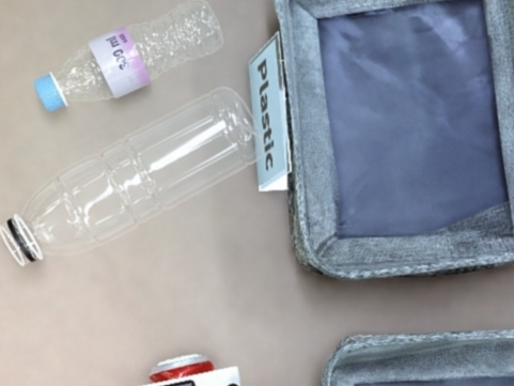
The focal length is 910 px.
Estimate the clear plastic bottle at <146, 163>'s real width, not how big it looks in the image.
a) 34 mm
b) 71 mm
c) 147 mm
b
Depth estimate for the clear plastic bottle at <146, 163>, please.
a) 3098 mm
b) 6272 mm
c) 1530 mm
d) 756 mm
d
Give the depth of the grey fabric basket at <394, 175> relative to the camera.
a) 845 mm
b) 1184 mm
a
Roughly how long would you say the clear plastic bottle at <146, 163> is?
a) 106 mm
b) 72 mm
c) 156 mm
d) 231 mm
d
